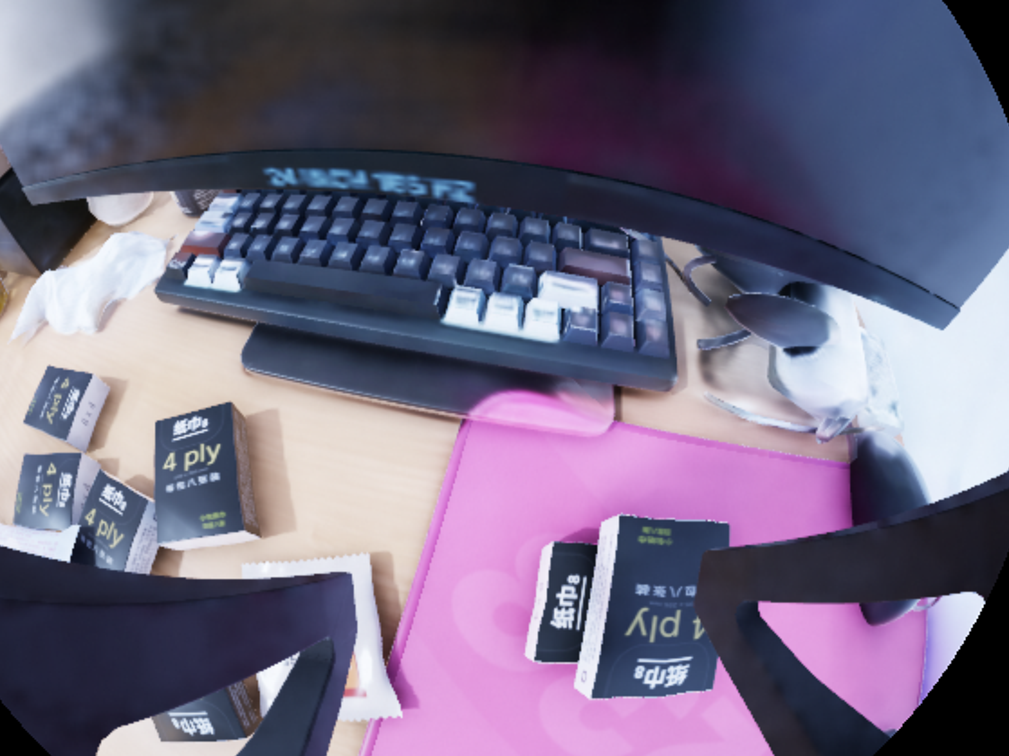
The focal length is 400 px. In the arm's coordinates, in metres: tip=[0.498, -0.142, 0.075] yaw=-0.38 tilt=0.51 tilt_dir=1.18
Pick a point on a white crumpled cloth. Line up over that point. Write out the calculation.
White crumpled cloth: pixel (67, 296)
Where the gripper would land: (495, 598)
Error right in the image ≈ -0.321 m
Error up in the image ≈ 0.149 m
Image right, in the arm's axes = (cos(yaw), sin(yaw)) = (cos(-0.38), sin(-0.38)) = (0.929, -0.371)
Image up, in the arm's axes = (-sin(yaw), cos(yaw)) = (0.371, 0.929)
Move = error right * image right + error up * image up = -0.321 * (0.929, -0.371) + 0.149 * (0.371, 0.929) = (-0.243, 0.258) m
New position = tip + move = (0.498, -0.142) + (-0.243, 0.258) = (0.255, 0.116) m
Length of the move = sqrt((-0.243)^2 + 0.258^2) = 0.354 m
Lined up already (within 0.02 m)? 0.354 >= 0.02, so no
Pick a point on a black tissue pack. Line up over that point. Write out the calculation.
Black tissue pack: pixel (71, 417)
Where the gripper would land: (495, 598)
Error right in the image ≈ -0.244 m
Error up in the image ≈ 0.055 m
Image right, in the arm's axes = (cos(yaw), sin(yaw)) = (cos(-0.38), sin(-0.38)) = (0.929, -0.371)
Image up, in the arm's axes = (-sin(yaw), cos(yaw)) = (0.371, 0.929)
Move = error right * image right + error up * image up = -0.244 * (0.929, -0.371) + 0.055 * (0.371, 0.929) = (-0.206, 0.142) m
New position = tip + move = (0.498, -0.142) + (-0.206, 0.142) = (0.292, 0.000) m
Length of the move = sqrt((-0.206)^2 + 0.142^2) = 0.250 m
Lined up already (within 0.02 m)? 0.250 >= 0.02, so no
